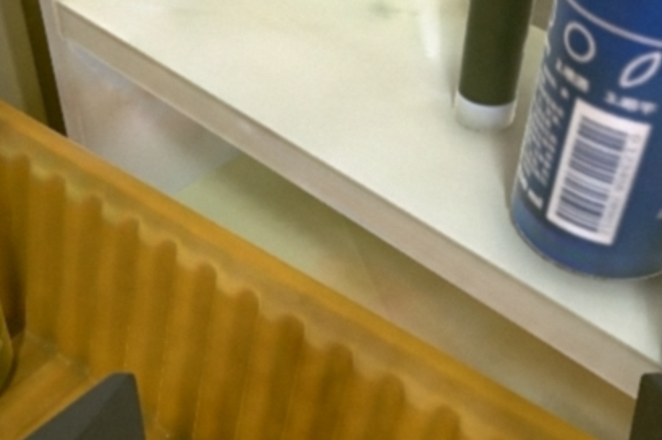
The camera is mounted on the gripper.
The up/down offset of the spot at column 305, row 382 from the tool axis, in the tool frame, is 70 mm down.
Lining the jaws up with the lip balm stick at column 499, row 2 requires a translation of 28 mm to the right and 19 mm up.
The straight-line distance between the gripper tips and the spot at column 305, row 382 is 112 mm.
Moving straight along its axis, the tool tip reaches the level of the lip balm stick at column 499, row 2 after 114 mm.
